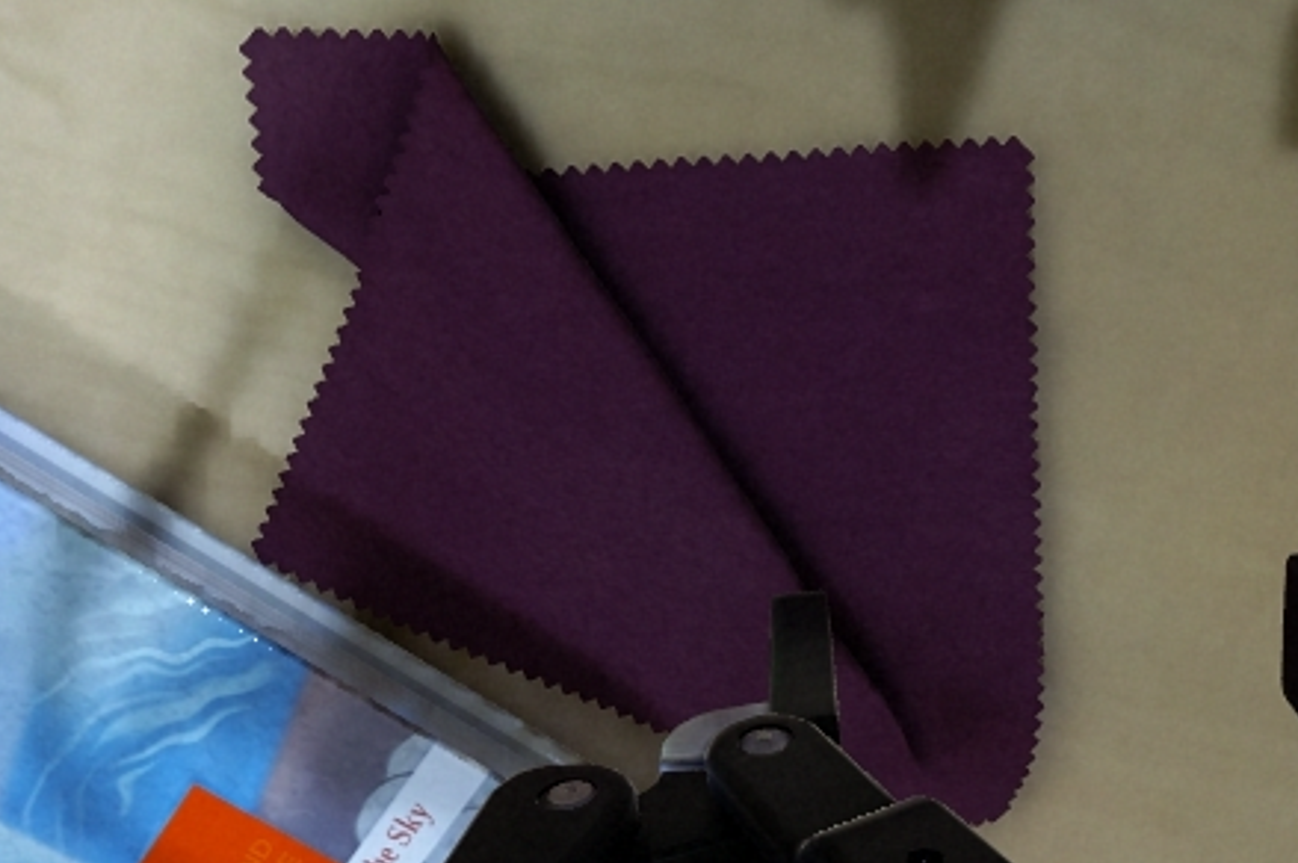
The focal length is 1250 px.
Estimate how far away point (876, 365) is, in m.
0.244
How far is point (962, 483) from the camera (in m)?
0.251
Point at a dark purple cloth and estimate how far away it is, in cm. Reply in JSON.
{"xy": [844, 359], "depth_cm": 24.3}
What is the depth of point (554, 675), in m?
0.261
